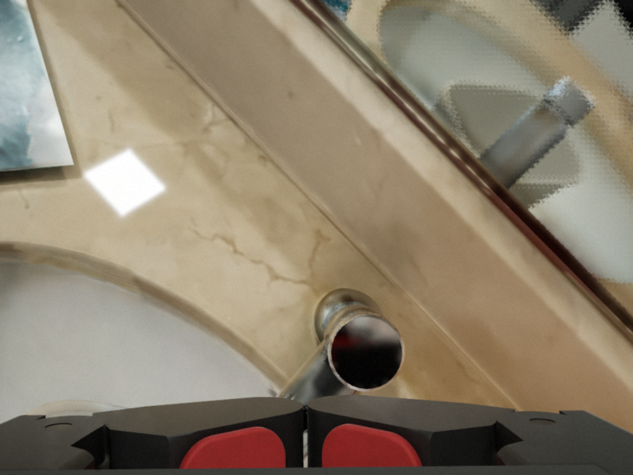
[INFO] distance camera to the point at x=256, y=294 (centimetres): 37.5
[INFO] Distance (the point at x=234, y=247, the point at x=183, y=297) (centimetres): 5.2
[INFO] the point at x=20, y=140 compared to the point at x=280, y=394, nearer: point at x=280, y=394
[INFO] dist the point at x=383, y=304 to the point at x=256, y=294 (centimetres): 9.9
[INFO] the point at x=234, y=247 z distance from camera (centimetres): 38.5
[INFO] depth separation the point at x=183, y=297 to the point at x=383, y=304 (centimetres): 6.5
[INFO] the point at x=505, y=401 distance from lens (centimetres): 42.5
